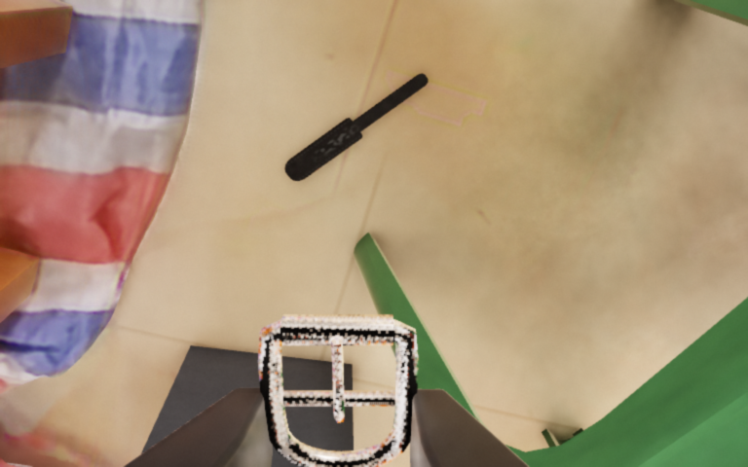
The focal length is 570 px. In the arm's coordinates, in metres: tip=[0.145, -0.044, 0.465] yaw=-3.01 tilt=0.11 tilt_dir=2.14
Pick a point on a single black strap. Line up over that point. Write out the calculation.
Single black strap: at (310, 164)
Spot straight below the gripper: (344, 80)
Error right in the image ≈ -0.027 m
Error up in the image ≈ -0.062 m
Image right, in the arm's axes = (cos(yaw), sin(yaw)) = (cos(-3.01), sin(-3.01)) = (-0.991, -0.131)
Image up, in the arm's axes = (-sin(yaw), cos(yaw)) = (0.131, -0.991)
Move = error right * image right + error up * image up = -0.027 * (-0.991, -0.131) + (-0.062) * (0.131, -0.991) = (0.019, 0.065) m
New position = tip + move = (0.145, -0.044) + (0.019, 0.065) = (0.164, 0.021) m
Distance to move = sqrt(0.019^2 + 0.065^2) = 0.068 m
Lined up to begin with (within 0.02 m)? 0.068 >= 0.02, so no
